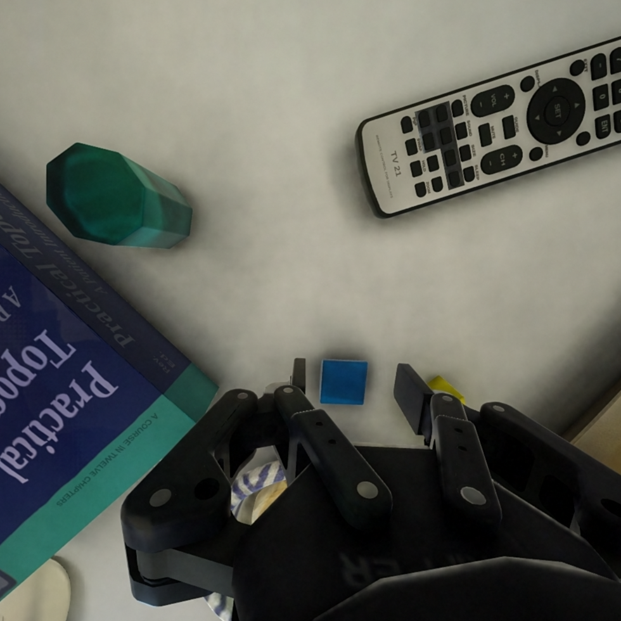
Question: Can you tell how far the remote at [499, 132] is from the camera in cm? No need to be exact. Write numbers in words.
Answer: Fourteen centimetres.

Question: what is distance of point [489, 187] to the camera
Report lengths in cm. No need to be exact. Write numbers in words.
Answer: Seventeen centimetres.

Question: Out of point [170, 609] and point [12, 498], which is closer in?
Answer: Point [12, 498].

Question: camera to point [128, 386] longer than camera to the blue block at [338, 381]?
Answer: No.

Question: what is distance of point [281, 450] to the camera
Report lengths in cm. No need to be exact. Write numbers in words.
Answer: Eleven centimetres.

